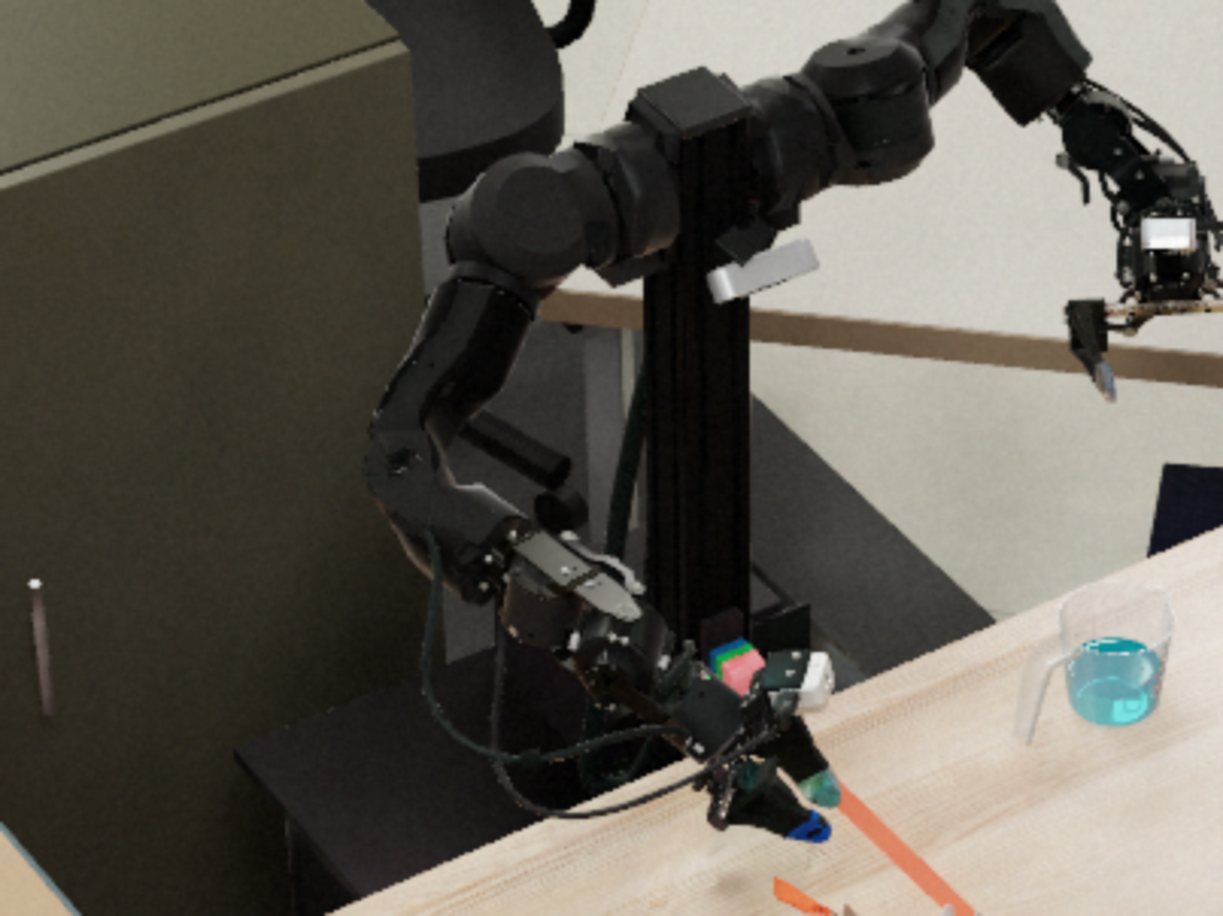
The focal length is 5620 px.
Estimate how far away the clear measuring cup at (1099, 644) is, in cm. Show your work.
Physical span ≈ 11.4 cm
Edges: (1083, 720), (1114, 579)
Span in pixels = √((1114 − 1083)² + (720 − 579)²) = 144 px
Distance from the camera = focal length × physical span / span in pixels = 5620 × 11.4 / 144 = 444.9 cm
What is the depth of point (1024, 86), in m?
4.444
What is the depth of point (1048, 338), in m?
4.886
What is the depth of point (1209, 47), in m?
5.253
